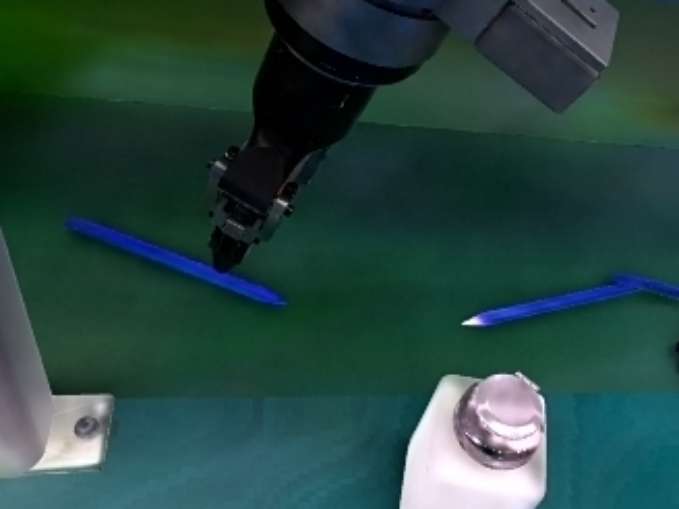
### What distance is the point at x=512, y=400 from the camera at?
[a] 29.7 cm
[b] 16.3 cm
a

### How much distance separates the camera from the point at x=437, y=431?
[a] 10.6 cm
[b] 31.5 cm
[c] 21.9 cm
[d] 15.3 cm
b

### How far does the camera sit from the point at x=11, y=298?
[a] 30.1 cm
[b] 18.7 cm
a

